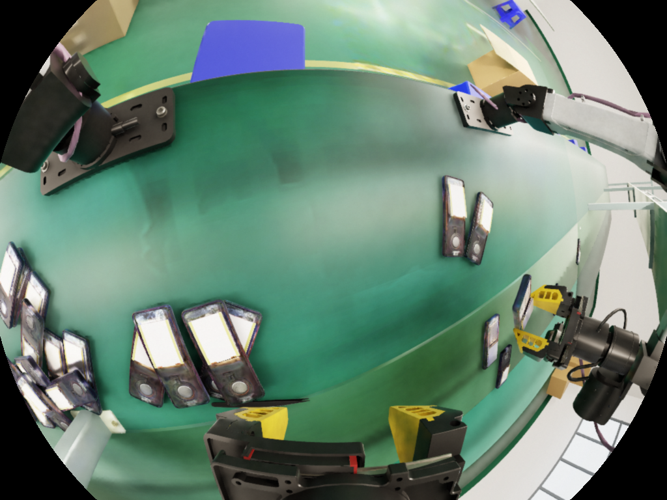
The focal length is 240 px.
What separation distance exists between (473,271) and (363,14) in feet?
5.824

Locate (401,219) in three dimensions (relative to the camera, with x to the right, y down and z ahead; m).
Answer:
(0.086, -0.039, 0.291)

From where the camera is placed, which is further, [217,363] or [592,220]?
[592,220]

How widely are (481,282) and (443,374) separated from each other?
0.572 ft

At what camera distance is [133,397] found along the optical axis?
17.7 centimetres

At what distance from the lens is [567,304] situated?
7.71 inches

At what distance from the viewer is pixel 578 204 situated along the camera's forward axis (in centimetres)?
69.4

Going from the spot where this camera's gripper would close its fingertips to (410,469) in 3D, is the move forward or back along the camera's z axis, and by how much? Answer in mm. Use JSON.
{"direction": "back", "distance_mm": 88}

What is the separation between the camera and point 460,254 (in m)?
0.322

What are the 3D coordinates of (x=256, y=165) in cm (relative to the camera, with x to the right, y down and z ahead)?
(-8.0, -8.7, 22.6)

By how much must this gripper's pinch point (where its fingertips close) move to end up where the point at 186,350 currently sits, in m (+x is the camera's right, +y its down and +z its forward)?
(-0.150, -0.025, 0.042)

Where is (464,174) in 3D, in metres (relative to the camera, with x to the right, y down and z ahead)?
(0.214, -0.123, 0.335)

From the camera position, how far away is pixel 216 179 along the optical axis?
0.213 meters

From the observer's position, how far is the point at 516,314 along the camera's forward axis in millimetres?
199

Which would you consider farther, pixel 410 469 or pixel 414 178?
pixel 414 178

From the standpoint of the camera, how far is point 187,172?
0.659 feet

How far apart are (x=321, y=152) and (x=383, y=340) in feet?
0.802

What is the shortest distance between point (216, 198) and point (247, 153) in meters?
0.056

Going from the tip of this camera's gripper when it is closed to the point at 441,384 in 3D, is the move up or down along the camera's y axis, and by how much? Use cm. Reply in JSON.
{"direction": "down", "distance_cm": 11.4}

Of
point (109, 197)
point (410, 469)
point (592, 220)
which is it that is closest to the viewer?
point (410, 469)

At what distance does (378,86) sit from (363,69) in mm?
1107

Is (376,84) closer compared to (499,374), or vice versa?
(376,84)

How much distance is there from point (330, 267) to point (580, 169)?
1592mm

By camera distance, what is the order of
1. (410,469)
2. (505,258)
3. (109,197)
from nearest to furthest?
1. (410,469)
2. (109,197)
3. (505,258)

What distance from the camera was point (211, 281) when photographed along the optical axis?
0.216m

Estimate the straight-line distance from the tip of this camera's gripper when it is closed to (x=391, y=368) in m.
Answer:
0.176

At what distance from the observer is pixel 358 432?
29.0cm
